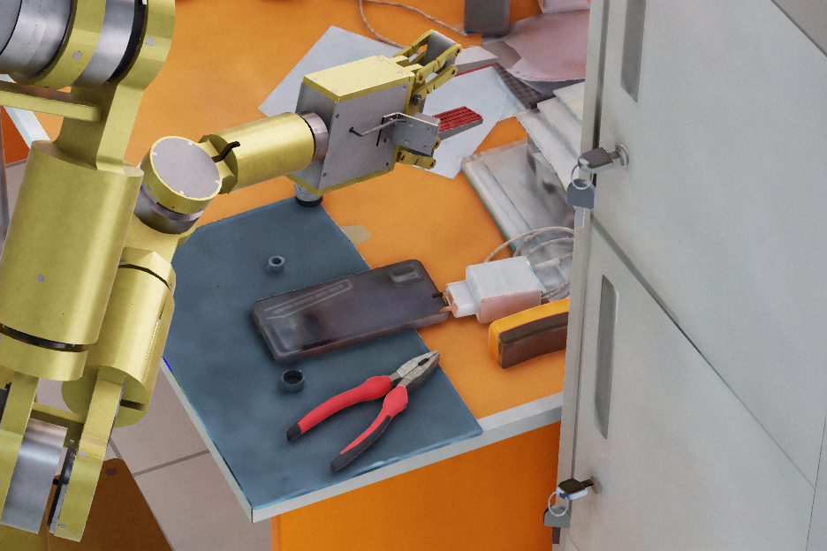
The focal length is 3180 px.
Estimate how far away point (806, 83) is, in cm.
212.1
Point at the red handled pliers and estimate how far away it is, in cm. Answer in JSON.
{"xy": [424, 364], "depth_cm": 272.1}
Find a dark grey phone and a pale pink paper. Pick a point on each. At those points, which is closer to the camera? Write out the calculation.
Dark grey phone: pixel (305, 331), depth: about 275.9 cm
Pale pink paper: pixel (558, 56), depth: about 303.6 cm
Depths: 275.9 < 303.6
Closer to the camera: dark grey phone
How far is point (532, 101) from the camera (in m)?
2.861
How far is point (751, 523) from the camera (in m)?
2.402
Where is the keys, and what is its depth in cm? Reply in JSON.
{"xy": [557, 520], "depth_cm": 266.8}
